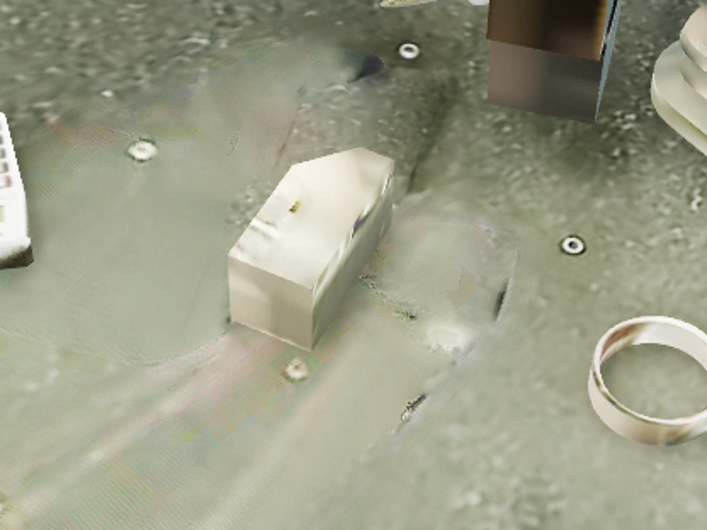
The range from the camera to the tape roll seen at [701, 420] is 1.2 metres.
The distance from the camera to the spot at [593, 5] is 1.2 metres.
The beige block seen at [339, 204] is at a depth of 1.3 metres.
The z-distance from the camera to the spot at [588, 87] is 1.2 metres.
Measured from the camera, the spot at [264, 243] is 1.3 metres away.
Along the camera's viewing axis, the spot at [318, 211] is 1.3 metres out.
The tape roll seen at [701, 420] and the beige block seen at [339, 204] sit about 0.3 metres from each other.
